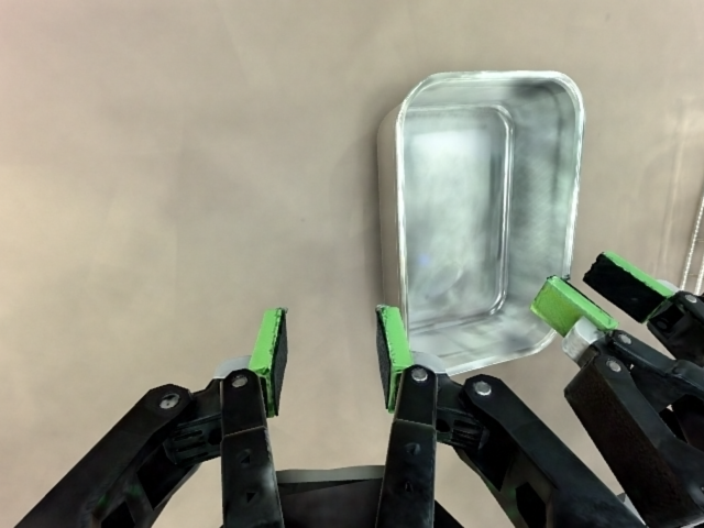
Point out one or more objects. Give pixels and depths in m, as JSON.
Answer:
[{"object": "wire lid rack", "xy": [703, 204], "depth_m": 0.359}]

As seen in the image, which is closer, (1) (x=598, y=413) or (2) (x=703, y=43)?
(1) (x=598, y=413)

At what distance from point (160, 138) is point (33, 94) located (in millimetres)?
60

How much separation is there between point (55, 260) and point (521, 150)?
311 mm

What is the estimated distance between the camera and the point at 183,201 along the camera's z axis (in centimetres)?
22.5

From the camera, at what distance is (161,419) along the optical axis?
0.331 feet

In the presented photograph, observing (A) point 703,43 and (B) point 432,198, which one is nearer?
(B) point 432,198

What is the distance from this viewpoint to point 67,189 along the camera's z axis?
0.206 metres

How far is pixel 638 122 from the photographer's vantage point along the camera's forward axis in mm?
316

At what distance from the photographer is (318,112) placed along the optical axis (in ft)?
0.775

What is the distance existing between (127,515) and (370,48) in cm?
25.5

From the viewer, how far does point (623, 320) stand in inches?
14.59

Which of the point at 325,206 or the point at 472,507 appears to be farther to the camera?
the point at 472,507

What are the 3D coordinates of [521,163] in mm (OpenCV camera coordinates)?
(126, -75, 275)

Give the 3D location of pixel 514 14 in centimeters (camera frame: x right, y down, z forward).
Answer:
(11.4, -17.5, 26.0)

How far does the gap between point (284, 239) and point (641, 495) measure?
0.705ft

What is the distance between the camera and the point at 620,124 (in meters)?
0.311

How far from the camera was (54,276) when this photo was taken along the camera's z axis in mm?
214
